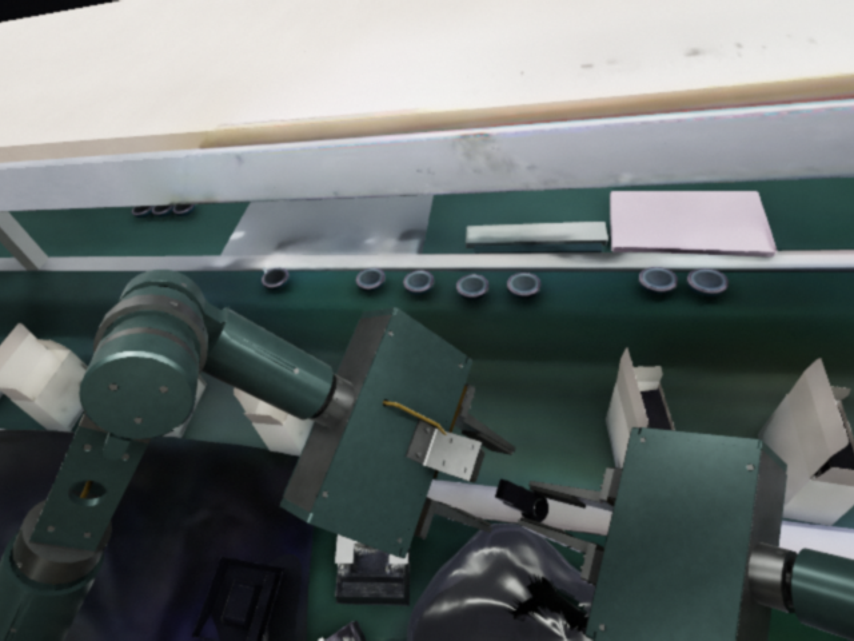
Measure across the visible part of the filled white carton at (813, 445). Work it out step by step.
Real size ≈ 14.7 cm
Edges: (795, 385), (837, 520)
Size in pixels = √((837 − 795)² + (520 − 385)²) = 141 px
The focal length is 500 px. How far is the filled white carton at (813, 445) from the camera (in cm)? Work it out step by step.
Depth = focal length × real size / size in pixels = 500 × 14.7 / 141 = 52.1 cm
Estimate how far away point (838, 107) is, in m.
0.258
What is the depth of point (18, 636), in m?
0.288
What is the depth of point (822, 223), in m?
0.822
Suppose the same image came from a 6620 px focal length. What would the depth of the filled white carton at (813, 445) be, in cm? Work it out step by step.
Depth = focal length × real size / size in pixels = 6620 × 14.7 / 141 = 690.2 cm
